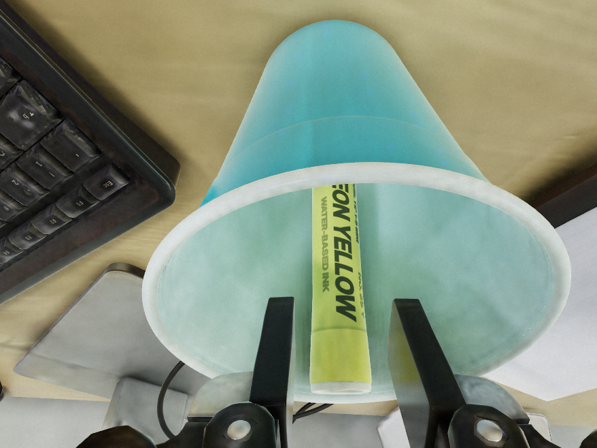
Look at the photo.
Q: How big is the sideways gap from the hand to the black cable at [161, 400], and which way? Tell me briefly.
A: Roughly 12.7cm left for the black cable at [161, 400].
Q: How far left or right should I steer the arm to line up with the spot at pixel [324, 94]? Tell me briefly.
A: Estimate: 0.6cm left.
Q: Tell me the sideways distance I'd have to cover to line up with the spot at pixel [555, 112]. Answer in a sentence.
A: It's 10.6cm right.
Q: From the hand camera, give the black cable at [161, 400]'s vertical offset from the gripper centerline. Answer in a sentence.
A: Move 17.7cm down.
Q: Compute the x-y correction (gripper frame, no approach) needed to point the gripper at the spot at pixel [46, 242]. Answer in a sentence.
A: To center the spot at pixel [46, 242] on the tool axis, the gripper moves 15.2cm left and 2.2cm down.
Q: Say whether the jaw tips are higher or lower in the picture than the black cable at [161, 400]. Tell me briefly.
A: The jaw tips are higher in the picture.
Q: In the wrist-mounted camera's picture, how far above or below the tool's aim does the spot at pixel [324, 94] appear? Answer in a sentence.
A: Go 6.1cm up.
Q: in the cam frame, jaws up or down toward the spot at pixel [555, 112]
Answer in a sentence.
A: It has to go up to point at the spot at pixel [555, 112].
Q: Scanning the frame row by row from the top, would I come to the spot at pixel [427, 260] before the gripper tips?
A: Yes.
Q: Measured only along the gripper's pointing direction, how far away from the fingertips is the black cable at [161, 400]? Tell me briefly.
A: Roughly 13.0cm.
